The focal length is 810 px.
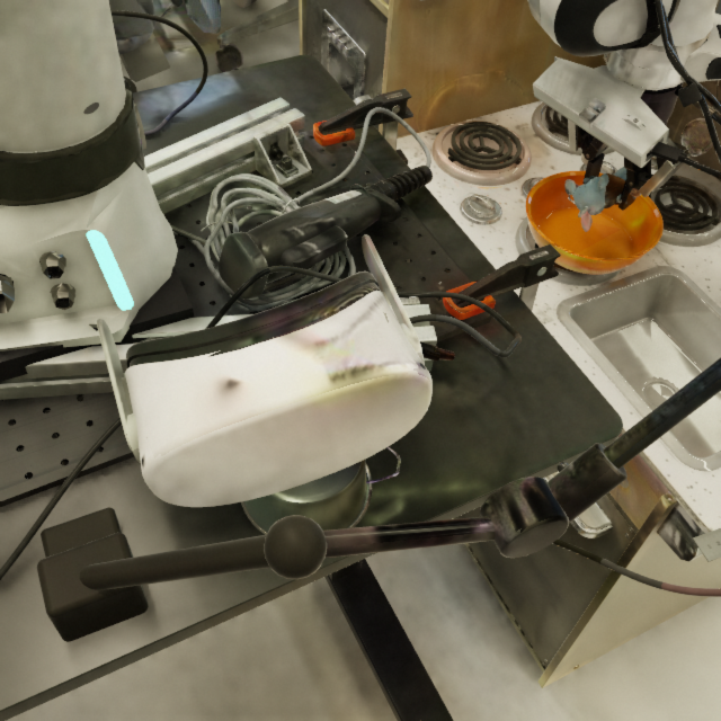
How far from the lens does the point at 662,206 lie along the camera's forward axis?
1032 millimetres

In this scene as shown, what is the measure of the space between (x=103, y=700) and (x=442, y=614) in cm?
52.1

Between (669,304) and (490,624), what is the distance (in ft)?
1.925

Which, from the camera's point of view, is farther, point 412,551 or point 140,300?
point 412,551

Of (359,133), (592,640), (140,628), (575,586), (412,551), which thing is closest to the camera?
(140,628)

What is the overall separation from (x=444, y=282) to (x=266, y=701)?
2.522 ft

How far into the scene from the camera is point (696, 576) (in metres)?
1.133

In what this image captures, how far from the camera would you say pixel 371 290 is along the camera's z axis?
501mm

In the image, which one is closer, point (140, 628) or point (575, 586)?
point (140, 628)

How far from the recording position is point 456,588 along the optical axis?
131.1 cm

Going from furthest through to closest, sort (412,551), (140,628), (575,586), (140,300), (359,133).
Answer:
(412,551)
(575,586)
(359,133)
(140,300)
(140,628)

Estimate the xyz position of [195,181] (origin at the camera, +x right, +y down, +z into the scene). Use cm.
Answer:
(-15.5, -16.7, 76.0)

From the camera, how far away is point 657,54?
72.7 centimetres

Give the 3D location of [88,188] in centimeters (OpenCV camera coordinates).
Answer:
(-17.6, -11.1, 52.5)

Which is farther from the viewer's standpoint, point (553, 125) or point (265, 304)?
point (553, 125)

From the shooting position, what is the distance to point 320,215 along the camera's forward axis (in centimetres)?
67.8

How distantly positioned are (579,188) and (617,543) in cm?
40.2

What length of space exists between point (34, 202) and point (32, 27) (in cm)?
11.8

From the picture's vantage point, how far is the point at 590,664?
1.244 meters

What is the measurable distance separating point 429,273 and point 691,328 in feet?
1.389

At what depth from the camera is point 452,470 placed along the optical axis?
602mm

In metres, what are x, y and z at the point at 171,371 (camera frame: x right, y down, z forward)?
(-0.108, 0.006, 0.465)

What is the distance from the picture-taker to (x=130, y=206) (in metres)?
0.564
